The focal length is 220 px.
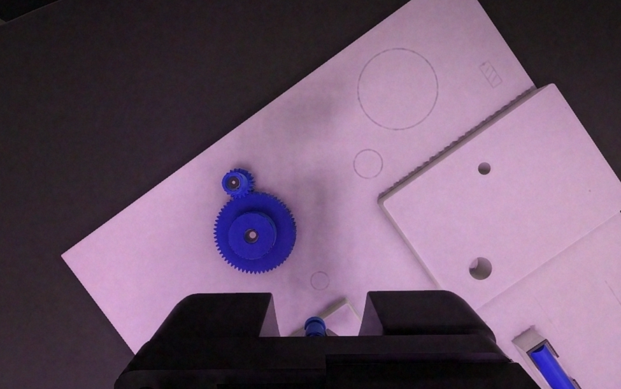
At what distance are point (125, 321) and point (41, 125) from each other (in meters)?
0.174

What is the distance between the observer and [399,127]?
17.3 cm

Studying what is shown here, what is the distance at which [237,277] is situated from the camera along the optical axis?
177mm

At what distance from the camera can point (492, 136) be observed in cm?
16.0

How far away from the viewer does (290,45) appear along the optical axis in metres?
0.178

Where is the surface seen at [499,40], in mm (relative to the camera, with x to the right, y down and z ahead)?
(146, -119, 171)

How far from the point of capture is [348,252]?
0.176 meters

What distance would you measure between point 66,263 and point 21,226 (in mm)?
53

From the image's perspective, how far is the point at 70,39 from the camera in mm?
172

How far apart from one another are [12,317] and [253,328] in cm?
29.4

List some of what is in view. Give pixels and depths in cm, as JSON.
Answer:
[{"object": "blue cylinder", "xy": [537, 355], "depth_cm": 16.4}]

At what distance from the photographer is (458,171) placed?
0.161 m

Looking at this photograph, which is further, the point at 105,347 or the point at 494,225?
the point at 105,347

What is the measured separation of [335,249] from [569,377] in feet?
0.659

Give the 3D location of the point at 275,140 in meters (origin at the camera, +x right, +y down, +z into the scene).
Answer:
(-0.028, -0.043, 0.173)

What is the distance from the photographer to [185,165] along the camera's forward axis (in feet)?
0.570
